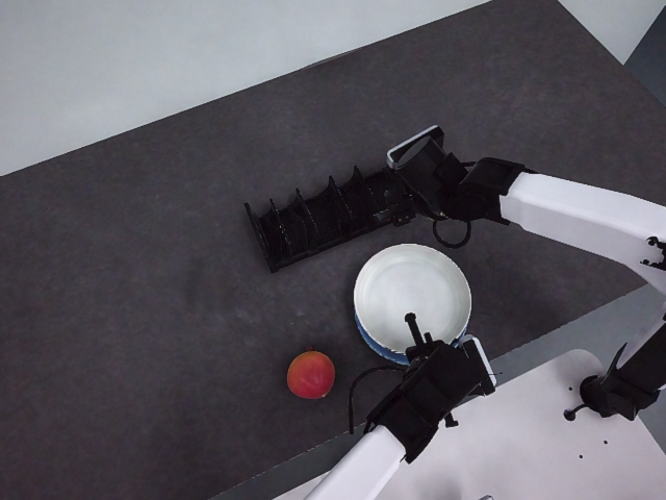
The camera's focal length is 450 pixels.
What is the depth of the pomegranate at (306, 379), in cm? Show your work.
True span: about 7.9 cm
Endpoints: (293, 393), (328, 358)
Apparent span = sqrt((328 - 293)^2 + (393 - 358)^2) = 49 px
Distance from the camera = focal length * true span / apparent span = 450 * 7.9 / 49 = 72.6 cm
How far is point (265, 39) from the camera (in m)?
0.975
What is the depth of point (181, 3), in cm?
83.4
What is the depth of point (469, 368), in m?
0.530
